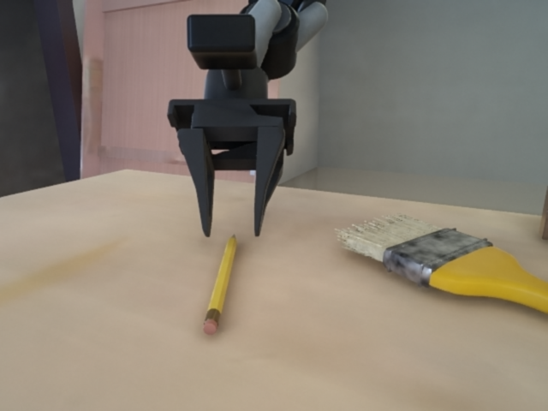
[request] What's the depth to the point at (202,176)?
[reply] 286 millimeters.
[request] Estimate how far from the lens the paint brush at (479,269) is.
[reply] 228 millimeters.
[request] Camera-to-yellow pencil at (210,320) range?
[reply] 194 millimeters.
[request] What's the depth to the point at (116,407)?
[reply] 151 millimeters.
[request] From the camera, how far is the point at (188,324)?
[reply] 204 millimeters.
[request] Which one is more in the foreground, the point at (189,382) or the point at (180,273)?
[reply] The point at (189,382).
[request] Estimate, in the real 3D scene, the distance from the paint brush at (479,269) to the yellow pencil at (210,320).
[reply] 160 millimeters.
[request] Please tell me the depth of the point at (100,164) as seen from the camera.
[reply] 1971 millimeters.
